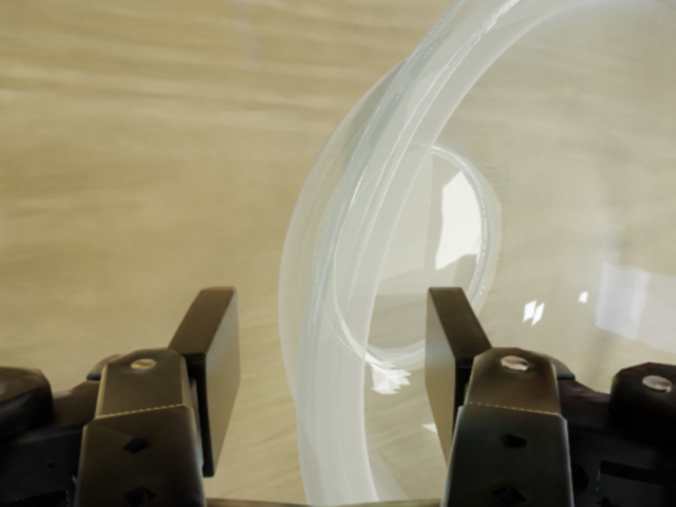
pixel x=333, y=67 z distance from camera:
20.5 centimetres
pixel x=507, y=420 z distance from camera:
7.9 centimetres
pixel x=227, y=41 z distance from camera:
18.4 centimetres
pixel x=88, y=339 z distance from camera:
17.9 centimetres
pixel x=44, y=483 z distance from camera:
9.9 centimetres
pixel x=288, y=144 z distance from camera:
20.1 centimetres
